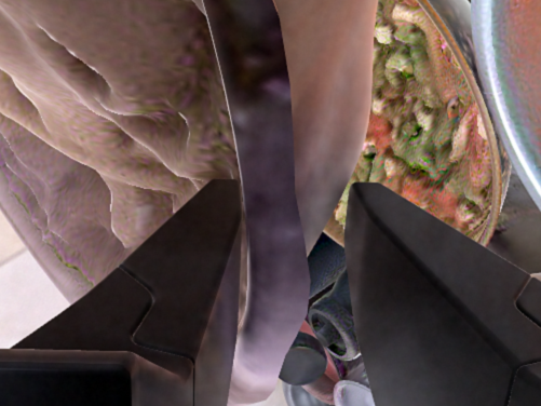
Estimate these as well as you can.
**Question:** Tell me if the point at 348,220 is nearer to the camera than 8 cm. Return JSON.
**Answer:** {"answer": false}

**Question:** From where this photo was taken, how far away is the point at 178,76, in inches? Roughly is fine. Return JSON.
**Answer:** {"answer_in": 5}

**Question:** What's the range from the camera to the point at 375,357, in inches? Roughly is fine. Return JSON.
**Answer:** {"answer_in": 4}

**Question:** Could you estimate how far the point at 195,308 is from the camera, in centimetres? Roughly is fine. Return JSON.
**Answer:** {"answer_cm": 7}

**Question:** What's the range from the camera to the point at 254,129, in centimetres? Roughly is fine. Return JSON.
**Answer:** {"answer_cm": 7}

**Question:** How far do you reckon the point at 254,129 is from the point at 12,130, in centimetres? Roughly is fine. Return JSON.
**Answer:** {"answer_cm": 15}

